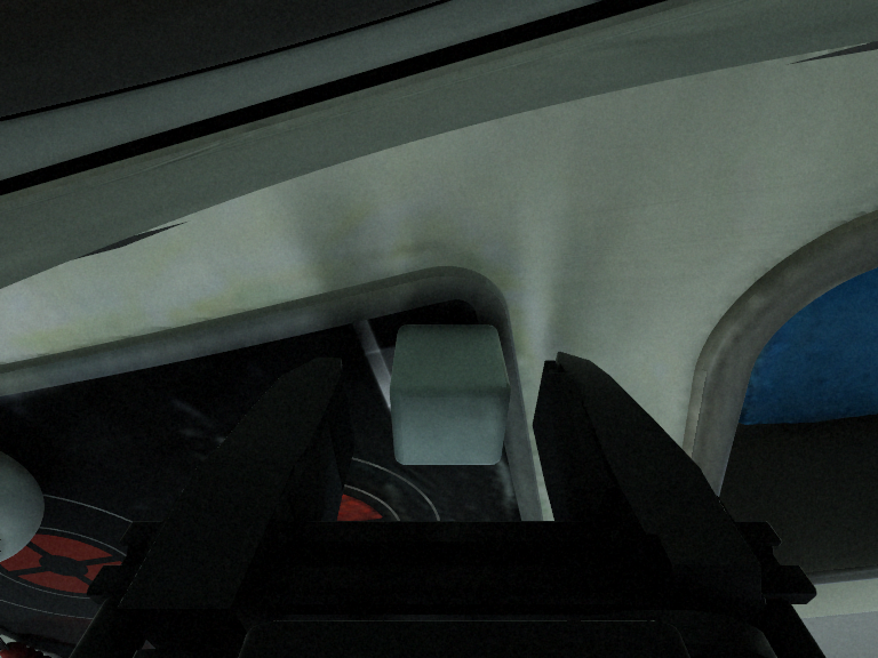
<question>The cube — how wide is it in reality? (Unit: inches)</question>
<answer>0.9</answer>
